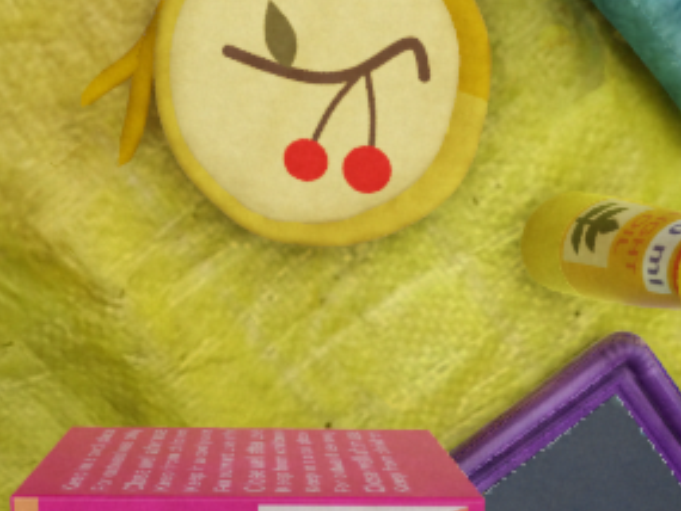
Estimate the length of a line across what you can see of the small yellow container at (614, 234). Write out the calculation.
True span ≈ 2.6 cm
Endpoints: (600, 300), (623, 198)
Apparent span = √((623 - 600)² + (300 - 198)²) = 105 px
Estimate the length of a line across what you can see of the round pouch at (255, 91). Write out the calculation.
True span ≈ 11.6 cm
Endpoints: (83, 91), (489, 91)
Apparent span = 489 - 83 = 406 px
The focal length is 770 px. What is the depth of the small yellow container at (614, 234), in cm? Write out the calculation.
Depth = focal length · true span / apparent span = 770 · 2.6 / 105 = 19.1 cm
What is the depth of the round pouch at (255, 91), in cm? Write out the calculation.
Depth = focal length · true span / apparent span = 770 · 11.6 / 406 = 22.0 cm
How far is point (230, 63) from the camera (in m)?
0.212
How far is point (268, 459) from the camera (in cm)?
9.9
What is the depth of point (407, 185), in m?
0.224
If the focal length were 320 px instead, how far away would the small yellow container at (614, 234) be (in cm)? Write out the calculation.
Depth = focal length · true span / apparent span = 320 · 2.6 / 105 = 7.9 cm
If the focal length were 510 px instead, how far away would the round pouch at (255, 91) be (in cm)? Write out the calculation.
Depth = focal length · true span / apparent span = 510 · 11.6 / 406 = 14.6 cm
